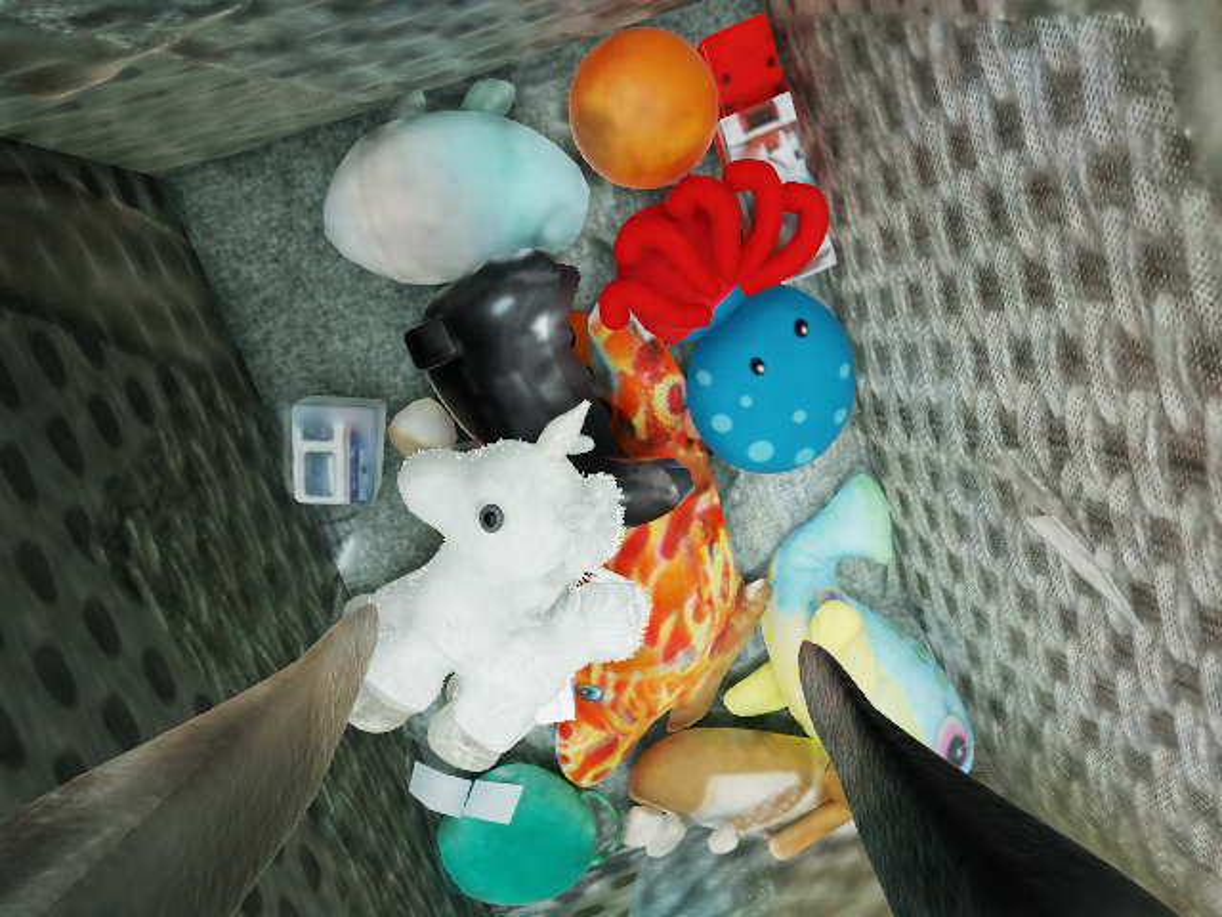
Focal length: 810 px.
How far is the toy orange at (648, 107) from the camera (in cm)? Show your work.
True size ≈ 7.1 cm
Edge pixels: (568, 107), (717, 107)
Apparent size = 717 − 568 = 149 px
Depth = focal length × true size ÷ apparent size = 810 × 7.1 ÷ 149 = 38.6 cm
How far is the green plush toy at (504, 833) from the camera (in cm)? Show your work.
True size ≈ 10.8 cm
Edge pixels: (437, 832), (622, 835)
Apparent size = √((622 − 437)² + (835 − 832)²) = 185 px
Depth = focal length × true size ÷ apparent size = 810 × 10.8 ÷ 185 = 47.3 cm
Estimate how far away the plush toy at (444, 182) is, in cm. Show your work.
True size ≈ 11.9 cm
Edge pixels: (324, 214), (564, 151)
Apparent size = √((564 − 324)² + (214 − 151)²) = 248 px
Depth = focal length × true size ÷ apparent size = 810 × 11.9 ÷ 248 = 38.9 cm
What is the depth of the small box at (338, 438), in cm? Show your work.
True size ≈ 5.4 cm
Edge pixels: (338, 397), (338, 503)
Apparent size = 503 − 397 = 106 px
Depth = focal length × true size ÷ apparent size = 810 × 5.4 ÷ 106 = 41.3 cm
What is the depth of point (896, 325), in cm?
41.2
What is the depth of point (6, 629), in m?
0.231
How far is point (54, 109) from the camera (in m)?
0.290
